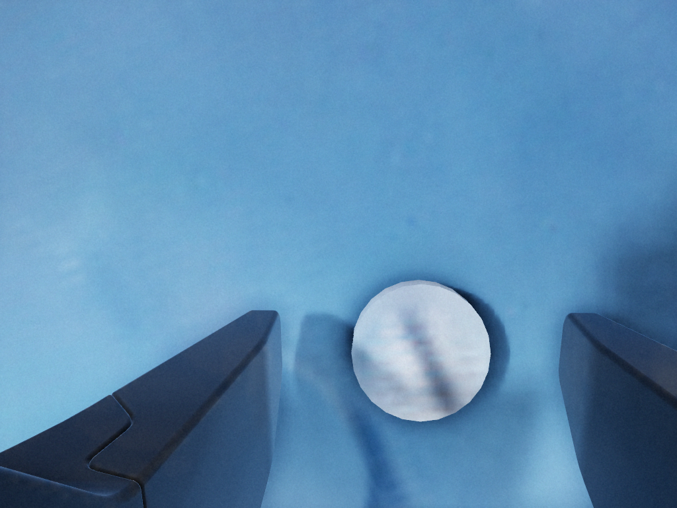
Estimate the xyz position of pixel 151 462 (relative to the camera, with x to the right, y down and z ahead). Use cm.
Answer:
(-1.5, 1.7, 6.3)

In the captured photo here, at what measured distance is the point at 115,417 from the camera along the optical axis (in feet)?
0.236

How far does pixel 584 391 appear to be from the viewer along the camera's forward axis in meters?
0.098

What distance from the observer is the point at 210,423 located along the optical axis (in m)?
0.076

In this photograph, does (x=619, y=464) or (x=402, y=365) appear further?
(x=402, y=365)

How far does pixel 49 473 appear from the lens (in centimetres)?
6.1

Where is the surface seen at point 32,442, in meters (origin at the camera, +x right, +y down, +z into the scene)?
(-0.026, 0.016, 0.067)

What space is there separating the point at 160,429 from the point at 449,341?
54 millimetres

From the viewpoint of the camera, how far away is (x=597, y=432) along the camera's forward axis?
94 millimetres

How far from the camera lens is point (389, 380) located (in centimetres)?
11.4

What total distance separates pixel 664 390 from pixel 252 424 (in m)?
0.045

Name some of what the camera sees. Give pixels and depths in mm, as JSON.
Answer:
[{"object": "short silver cylinder", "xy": [439, 369], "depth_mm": 114}]

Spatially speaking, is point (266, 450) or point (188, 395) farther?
point (266, 450)

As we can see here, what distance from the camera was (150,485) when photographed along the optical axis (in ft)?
0.203

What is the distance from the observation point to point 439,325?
113mm

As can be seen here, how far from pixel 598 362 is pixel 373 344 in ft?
0.109
